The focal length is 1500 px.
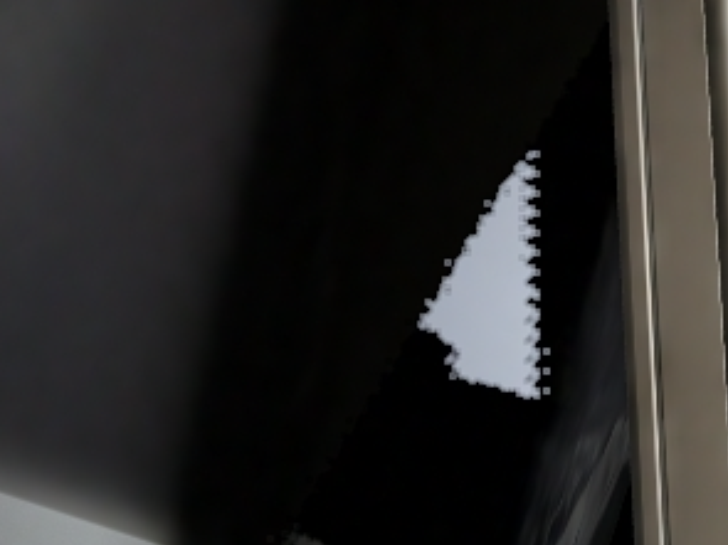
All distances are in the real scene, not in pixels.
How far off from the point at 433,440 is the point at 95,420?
0.353ft

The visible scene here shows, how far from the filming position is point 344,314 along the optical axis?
0.160m

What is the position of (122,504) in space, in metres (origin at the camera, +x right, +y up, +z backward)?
(-0.019, -0.018, -0.119)

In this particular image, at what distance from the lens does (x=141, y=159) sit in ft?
0.352

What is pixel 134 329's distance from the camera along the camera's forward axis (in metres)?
0.113

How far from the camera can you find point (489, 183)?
20.8 centimetres

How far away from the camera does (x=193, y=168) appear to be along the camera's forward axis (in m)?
0.116

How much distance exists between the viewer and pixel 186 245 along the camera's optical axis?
0.118 meters

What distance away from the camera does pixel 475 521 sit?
0.256 metres

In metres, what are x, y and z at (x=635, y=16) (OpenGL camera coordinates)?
(0.018, 0.017, -0.096)

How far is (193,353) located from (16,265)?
0.032 meters

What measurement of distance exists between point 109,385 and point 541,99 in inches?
5.08

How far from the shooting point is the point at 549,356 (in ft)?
0.941

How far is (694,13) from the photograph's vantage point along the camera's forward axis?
0.313ft

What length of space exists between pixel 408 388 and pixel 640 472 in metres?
0.102

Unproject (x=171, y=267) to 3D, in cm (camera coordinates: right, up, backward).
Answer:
(-1.5, 0.0, -11.6)
